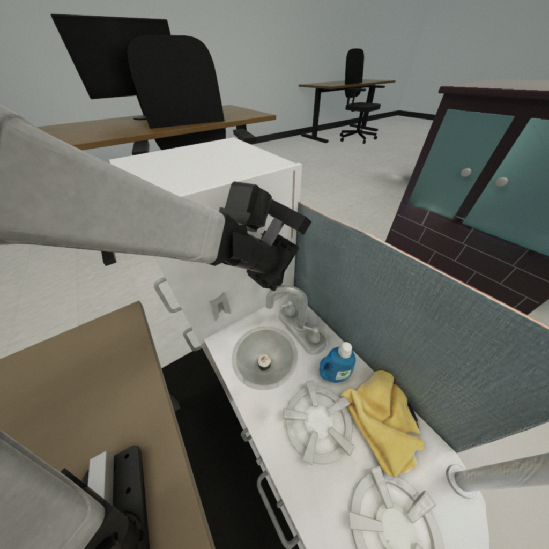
The blue detergent bottle seen at [336, 372] has a depth from the camera of eighteen inches.
In camera coordinates, the yellow cloth seen at [383, 410] has a depth of seventeen inches.
From where the picture was taken, the spot at pixel [172, 438] is about thirteen inches away.
The estimated depth of the sink bowl seen at [277, 345] from the camera is twenty-three inches.
The camera is separated from the spout seen at [303, 299] by nineteen inches.
The distance from the camera to the spot at pixel [223, 343] is twenty-two inches.
As for the spot at pixel [128, 348] and the spot at pixel [75, 521], the farther away is the spot at pixel [128, 348].
In camera coordinates, the spot at pixel [127, 422] has a depth of fourteen inches.
